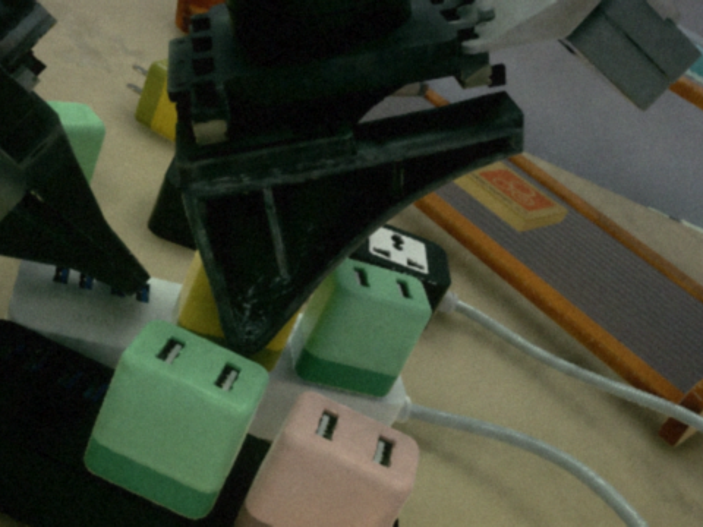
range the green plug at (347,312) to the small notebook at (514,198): 306 millimeters
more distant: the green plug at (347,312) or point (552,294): Point (552,294)
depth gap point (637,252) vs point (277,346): 309 millimeters
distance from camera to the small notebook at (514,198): 597 millimeters
